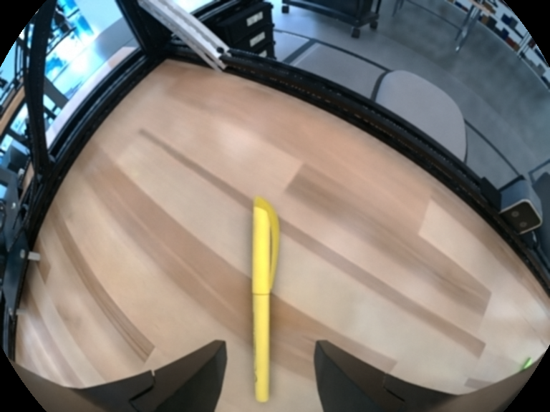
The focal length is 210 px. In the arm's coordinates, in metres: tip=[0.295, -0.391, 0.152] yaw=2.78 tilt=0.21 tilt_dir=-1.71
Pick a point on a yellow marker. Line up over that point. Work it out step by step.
Yellow marker: at (259, 305)
Spot straight below the gripper: (274, 321)
Gap right in the image ≈ -0.008 m
Gap up in the image ≈ 0.012 m
Image right, in the arm's axes = (cos(yaw), sin(yaw)) = (cos(2.78), sin(2.78)) = (-0.935, 0.354)
Image up, in the arm's axes = (-sin(yaw), cos(yaw)) = (-0.354, -0.935)
Move = gap right × image right + gap up × image up = -0.008 × (-0.935, 0.354) + 0.012 × (-0.354, -0.935) = (0.003, -0.014) m
Target = tip + move = (0.295, -0.391) + (0.003, -0.014) = (0.298, -0.405) m
Length of the move = √(0.003² + (-0.014)²) = 0.014 m
Already lined up (within 0.02 m)? 0.014 < 0.02, so yes
